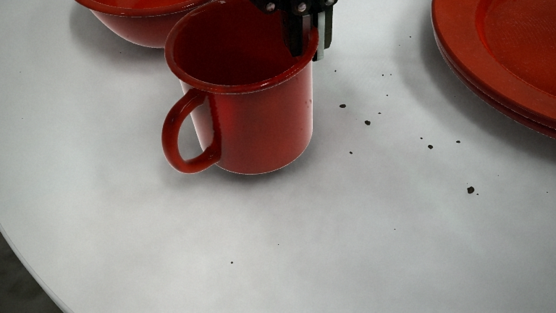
From the viewpoint, the spot at (x=449, y=34) is farther than the spot at (x=519, y=221) by approximately 71 mm.
Seen from the camera, the red mug at (x=254, y=77) lies at a depth of 397 mm.
The segment joining the red mug at (x=254, y=77) and the spot at (x=48, y=222) has a length of 171 mm.
